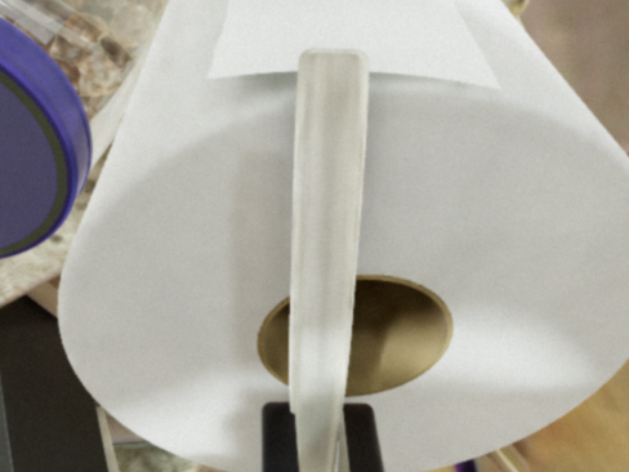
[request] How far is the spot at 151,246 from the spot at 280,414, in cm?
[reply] My estimate is 4.2 cm.
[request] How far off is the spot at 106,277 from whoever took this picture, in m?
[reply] 0.124 m.
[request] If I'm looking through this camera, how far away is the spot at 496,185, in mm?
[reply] I'd say 112 mm.
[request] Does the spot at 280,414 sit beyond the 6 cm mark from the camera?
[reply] yes
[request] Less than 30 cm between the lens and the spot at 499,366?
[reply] yes
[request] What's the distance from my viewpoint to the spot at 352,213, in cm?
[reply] Somewhere near 8.9 cm.
